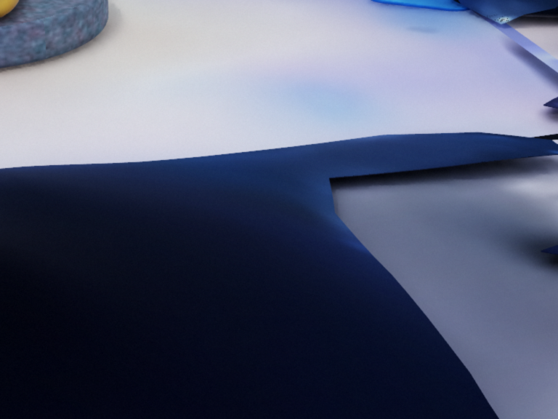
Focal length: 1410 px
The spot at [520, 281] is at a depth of 20.9 inches.
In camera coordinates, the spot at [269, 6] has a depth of 31.8 inches.
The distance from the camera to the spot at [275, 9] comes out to 31.6 inches.
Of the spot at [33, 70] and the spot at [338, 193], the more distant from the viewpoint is the spot at [33, 70].
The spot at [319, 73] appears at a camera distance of 28.2 inches.
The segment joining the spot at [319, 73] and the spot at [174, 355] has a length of 12.6 inches.
